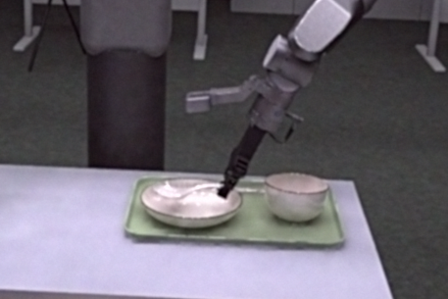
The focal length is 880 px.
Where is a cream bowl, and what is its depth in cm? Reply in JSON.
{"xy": [285, 198], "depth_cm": 150.7}
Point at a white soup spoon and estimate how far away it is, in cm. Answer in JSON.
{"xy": [178, 192], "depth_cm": 157.5}
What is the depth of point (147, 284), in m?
1.34
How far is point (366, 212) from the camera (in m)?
3.16
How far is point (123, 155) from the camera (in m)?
1.85
